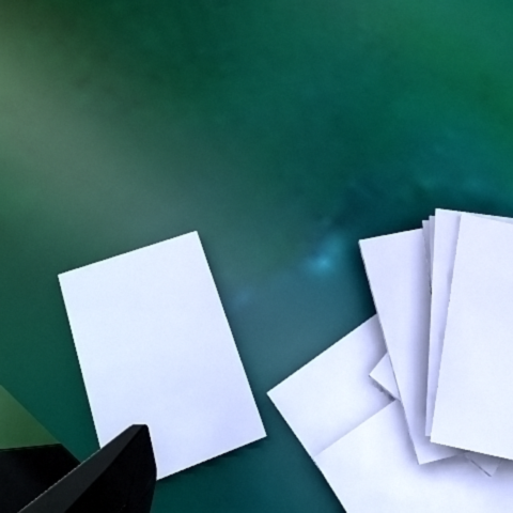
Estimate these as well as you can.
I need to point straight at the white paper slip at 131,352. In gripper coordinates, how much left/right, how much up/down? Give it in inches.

3.0 inches to the left and 1.7 inches down

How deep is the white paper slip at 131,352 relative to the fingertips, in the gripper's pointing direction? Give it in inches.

Around 3.4 inches

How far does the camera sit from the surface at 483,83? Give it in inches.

Around 10.8 inches

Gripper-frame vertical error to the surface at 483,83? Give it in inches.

1.2 inches up

